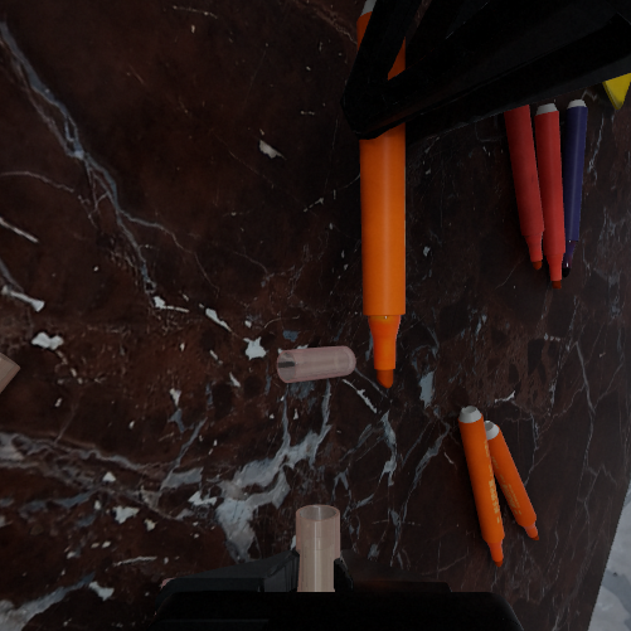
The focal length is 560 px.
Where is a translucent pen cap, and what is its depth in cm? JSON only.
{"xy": [302, 363], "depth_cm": 23.8}
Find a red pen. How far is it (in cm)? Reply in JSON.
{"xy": [554, 217], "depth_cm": 38.7}
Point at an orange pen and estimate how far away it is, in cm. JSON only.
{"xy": [486, 488], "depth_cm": 35.5}
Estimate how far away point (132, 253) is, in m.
0.20
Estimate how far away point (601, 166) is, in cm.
46.0
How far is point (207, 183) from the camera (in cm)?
21.4
